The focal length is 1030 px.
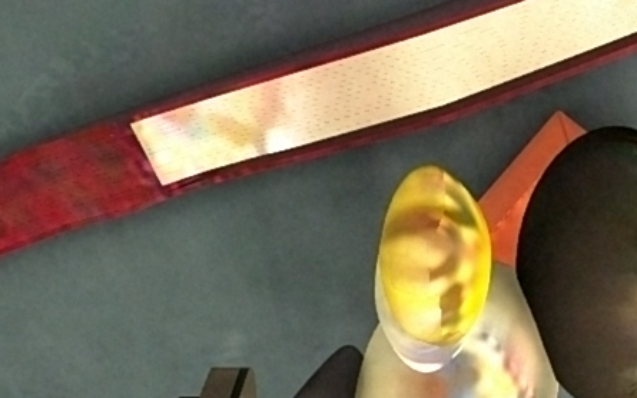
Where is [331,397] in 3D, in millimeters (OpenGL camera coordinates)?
(3, -48, -251)

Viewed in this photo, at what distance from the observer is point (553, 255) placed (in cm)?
25.6

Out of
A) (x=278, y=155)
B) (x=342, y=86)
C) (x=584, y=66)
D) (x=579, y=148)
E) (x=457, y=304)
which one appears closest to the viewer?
(x=457, y=304)

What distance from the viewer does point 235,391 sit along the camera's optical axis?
0.171 m

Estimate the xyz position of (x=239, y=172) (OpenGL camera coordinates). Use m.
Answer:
(-0.026, 0.009, -0.354)

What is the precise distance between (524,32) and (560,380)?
107 mm

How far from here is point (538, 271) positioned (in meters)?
0.261

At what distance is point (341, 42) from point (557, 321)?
13.0 centimetres

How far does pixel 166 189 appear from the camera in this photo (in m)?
0.364

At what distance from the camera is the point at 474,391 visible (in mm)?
238

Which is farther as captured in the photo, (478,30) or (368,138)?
(368,138)

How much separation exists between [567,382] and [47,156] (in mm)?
197

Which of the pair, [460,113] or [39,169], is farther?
[39,169]

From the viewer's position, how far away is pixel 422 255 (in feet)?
0.619

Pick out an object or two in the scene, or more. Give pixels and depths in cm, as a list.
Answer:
- dark red folded fan (173, 141): 35.4 cm

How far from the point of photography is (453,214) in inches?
7.76

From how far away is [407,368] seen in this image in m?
0.236

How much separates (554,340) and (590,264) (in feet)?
0.082
